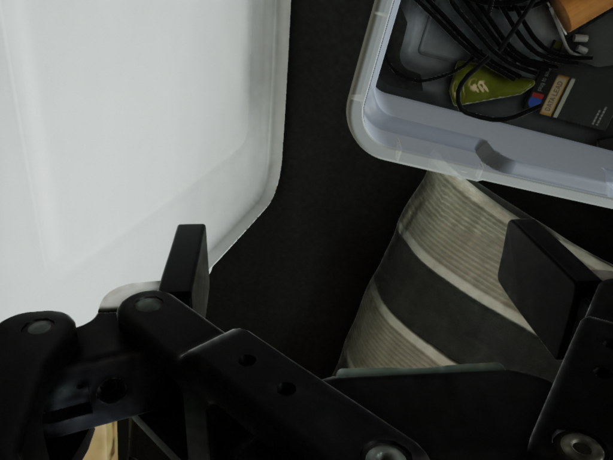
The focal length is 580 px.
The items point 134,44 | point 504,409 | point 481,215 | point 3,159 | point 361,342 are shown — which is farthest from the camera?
point 361,342

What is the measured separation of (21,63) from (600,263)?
512 mm

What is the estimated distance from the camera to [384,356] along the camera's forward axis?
2.042 feet

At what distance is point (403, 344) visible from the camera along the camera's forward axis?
60.8 cm

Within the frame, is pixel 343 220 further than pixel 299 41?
Yes

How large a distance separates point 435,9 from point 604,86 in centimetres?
20.1

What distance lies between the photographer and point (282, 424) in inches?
2.99

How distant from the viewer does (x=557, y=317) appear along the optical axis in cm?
13.3

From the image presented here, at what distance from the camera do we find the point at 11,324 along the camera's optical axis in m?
0.102

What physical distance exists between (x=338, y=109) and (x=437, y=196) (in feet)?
0.477

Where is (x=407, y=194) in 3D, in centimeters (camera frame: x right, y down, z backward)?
(11.7, -4.1, -66.6)

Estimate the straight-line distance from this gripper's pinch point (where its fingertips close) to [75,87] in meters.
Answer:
0.202

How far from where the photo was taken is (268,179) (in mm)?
642

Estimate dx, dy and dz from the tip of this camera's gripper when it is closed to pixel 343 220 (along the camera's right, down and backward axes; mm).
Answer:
(32, -12, -511)

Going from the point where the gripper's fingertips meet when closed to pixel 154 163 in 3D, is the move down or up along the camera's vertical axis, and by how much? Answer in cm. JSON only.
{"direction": "up", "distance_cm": 4.6}

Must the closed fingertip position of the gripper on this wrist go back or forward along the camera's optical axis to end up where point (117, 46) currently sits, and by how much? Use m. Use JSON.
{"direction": "forward", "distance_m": 0.156}

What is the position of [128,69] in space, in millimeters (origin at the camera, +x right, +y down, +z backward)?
(-105, -95, -341)

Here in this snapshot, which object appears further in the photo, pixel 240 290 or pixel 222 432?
pixel 240 290

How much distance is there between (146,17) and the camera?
1.135 feet

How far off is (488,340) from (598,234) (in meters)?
0.233

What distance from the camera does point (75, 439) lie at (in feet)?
0.352

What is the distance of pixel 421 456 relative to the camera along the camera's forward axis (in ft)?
0.233

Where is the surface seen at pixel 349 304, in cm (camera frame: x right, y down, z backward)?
(5.4, 9.5, -73.2)

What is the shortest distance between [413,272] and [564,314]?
472 millimetres

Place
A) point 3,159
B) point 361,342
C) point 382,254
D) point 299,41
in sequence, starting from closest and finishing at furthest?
point 3,159, point 299,41, point 361,342, point 382,254

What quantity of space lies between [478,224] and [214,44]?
11.41 inches
